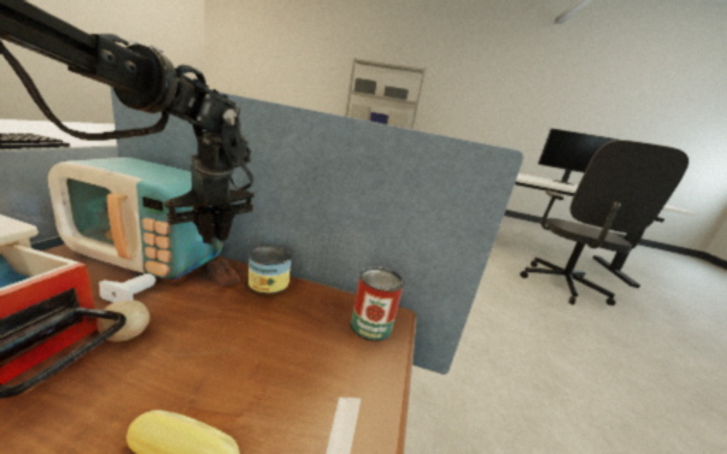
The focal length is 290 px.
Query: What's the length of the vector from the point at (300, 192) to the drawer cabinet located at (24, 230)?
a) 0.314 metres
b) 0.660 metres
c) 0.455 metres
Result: a
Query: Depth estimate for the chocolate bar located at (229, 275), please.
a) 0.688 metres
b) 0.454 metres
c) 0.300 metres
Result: b
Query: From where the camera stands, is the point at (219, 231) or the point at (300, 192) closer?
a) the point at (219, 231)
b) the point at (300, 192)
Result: a
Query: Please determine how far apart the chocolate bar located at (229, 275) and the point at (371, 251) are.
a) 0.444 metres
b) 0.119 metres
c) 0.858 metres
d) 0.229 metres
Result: d
